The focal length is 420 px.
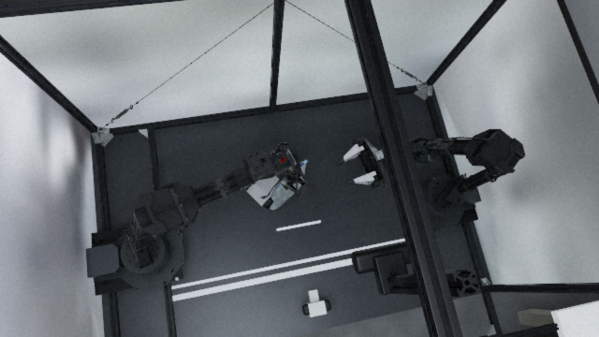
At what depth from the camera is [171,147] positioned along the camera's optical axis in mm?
1420

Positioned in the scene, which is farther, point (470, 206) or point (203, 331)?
point (470, 206)

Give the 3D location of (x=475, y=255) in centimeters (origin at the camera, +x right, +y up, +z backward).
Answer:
(58.6, -28.8, -139.6)

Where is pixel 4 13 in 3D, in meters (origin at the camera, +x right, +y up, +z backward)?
(-0.560, 0.294, -0.796)

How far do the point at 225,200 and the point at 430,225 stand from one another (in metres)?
1.10

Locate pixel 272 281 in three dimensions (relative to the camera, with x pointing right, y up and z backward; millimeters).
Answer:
(-84, -357, -1331)

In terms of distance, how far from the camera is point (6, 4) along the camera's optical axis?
787 mm

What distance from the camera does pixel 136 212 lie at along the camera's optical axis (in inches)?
35.41

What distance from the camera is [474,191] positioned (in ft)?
4.53

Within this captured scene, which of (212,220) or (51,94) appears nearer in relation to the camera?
(51,94)

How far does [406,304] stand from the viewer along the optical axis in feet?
4.42

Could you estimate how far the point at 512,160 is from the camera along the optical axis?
1006 mm

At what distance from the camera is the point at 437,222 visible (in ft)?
4.54

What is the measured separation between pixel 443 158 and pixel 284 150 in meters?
0.71

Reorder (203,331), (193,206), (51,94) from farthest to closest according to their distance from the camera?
(203,331) > (51,94) > (193,206)

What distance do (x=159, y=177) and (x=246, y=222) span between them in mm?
324

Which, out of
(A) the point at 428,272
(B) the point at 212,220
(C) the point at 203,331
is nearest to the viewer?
(A) the point at 428,272

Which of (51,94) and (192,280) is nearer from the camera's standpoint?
(51,94)

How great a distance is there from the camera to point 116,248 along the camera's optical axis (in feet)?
4.01

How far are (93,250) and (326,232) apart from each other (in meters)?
0.71

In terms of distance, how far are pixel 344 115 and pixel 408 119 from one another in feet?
0.77

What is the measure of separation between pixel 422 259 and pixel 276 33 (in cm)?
80.0

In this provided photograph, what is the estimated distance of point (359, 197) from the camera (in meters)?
1.43
